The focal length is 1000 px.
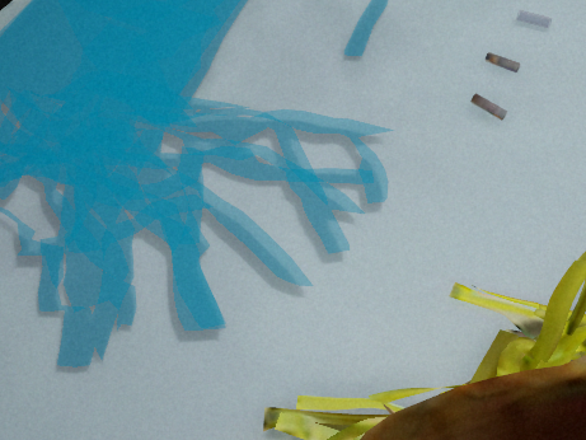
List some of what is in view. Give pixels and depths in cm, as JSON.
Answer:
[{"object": "blue fringed sheet", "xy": [73, 71], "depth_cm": 48.6}]

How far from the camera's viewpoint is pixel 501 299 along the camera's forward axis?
374 mm

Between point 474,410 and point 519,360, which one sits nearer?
point 474,410

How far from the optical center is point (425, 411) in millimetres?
276

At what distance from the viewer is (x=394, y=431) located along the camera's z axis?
279 millimetres

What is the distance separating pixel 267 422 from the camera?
1.096 feet

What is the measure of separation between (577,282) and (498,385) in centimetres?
7.2

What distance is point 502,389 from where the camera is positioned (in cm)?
26.6

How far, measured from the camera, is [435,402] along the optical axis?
0.901ft

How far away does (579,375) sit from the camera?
0.835 feet

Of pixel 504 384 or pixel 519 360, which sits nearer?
pixel 504 384

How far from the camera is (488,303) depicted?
0.373 m

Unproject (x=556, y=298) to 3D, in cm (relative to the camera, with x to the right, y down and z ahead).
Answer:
(8.6, 2.6, 32.6)

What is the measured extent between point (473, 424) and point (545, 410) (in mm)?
21

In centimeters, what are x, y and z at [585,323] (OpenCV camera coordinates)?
(10.7, 3.8, 36.4)

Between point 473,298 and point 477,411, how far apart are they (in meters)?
0.109
